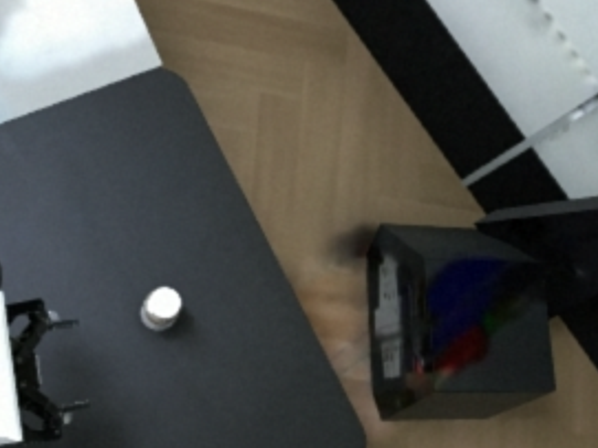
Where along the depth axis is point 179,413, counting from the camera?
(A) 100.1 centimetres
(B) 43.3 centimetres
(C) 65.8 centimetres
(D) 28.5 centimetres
A
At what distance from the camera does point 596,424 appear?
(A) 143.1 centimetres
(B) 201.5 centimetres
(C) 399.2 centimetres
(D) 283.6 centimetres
B
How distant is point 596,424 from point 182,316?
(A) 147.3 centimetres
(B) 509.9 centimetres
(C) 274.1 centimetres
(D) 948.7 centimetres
A
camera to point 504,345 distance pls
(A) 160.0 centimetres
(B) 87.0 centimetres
A
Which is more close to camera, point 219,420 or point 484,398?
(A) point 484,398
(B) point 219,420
B
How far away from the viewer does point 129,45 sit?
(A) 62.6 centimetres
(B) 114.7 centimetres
B
